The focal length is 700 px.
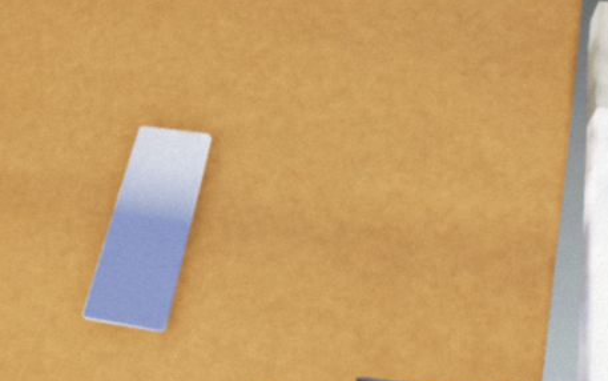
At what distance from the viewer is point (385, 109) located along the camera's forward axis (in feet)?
0.660

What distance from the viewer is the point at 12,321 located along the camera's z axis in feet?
0.621

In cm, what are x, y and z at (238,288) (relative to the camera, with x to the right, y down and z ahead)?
(-1.7, 2.6, 18.6)

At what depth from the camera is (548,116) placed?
0.195m

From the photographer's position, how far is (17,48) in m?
0.226

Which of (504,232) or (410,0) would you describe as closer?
(504,232)

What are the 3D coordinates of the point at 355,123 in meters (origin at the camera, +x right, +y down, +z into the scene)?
(0.015, -0.019, 0.201)

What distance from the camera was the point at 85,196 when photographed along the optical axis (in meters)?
0.201

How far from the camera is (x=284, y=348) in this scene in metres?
0.179

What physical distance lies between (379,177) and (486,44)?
0.173ft

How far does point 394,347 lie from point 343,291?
1.9 cm

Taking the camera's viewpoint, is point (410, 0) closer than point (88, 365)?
No

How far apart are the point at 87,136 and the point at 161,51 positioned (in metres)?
0.035

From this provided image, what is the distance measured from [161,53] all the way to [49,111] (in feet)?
0.126

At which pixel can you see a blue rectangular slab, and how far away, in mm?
[165, 185], 197 mm

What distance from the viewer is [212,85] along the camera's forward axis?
0.696ft

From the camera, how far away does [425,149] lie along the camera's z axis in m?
0.195

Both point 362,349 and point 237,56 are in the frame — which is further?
point 237,56
